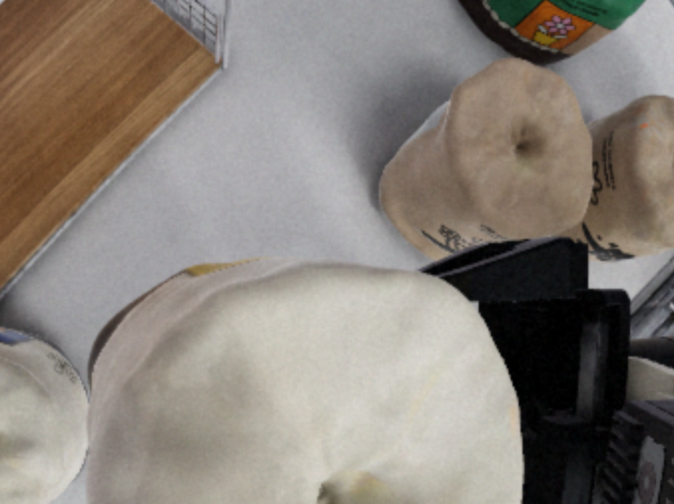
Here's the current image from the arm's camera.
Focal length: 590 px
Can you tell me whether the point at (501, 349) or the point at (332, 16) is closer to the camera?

I'd say the point at (501, 349).

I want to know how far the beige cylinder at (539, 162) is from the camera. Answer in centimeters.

Depth: 34.2 centimeters.

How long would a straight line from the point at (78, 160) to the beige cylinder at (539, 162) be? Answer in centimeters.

I'd say 30.2 centimeters.

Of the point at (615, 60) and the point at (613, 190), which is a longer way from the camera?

The point at (615, 60) is further away.

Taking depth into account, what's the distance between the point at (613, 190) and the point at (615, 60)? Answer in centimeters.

Roughly 20.8 centimeters.

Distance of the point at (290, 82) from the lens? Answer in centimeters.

I'd say 42.8 centimeters.

